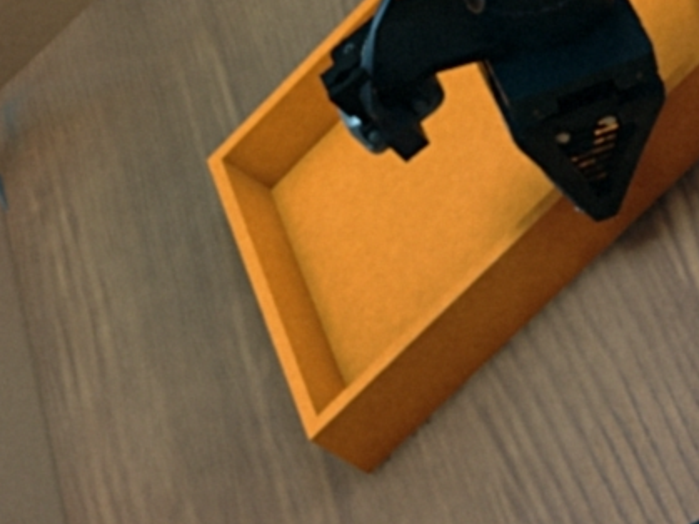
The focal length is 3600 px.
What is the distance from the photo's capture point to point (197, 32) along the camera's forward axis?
6.321ft

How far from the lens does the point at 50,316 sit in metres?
1.905

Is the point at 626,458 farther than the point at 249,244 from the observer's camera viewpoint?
No

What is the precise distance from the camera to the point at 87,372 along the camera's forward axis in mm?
1855

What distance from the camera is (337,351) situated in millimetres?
1701

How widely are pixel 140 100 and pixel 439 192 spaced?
0.288 m

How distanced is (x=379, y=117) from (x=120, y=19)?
528 millimetres

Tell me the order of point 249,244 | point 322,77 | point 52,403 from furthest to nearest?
1. point 52,403
2. point 249,244
3. point 322,77

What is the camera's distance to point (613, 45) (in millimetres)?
1486

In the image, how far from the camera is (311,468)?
5.523 feet

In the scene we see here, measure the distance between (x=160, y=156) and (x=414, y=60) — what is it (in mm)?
419

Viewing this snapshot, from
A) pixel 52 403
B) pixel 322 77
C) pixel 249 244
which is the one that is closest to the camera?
pixel 322 77

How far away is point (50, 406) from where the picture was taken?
6.121 ft

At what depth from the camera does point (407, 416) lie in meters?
1.632

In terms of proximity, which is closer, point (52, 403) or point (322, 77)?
point (322, 77)

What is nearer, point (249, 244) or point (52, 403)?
point (249, 244)

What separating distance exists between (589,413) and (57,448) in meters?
0.382

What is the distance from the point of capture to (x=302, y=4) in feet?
6.121

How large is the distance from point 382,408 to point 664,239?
0.153 metres

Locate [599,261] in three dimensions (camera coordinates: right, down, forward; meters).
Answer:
(0.111, 0.000, 1.600)

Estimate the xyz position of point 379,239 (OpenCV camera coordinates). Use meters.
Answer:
(0.014, -0.011, 1.717)

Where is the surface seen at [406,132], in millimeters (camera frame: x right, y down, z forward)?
(24, -54, 1495)

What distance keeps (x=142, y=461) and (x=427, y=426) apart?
20.5 cm
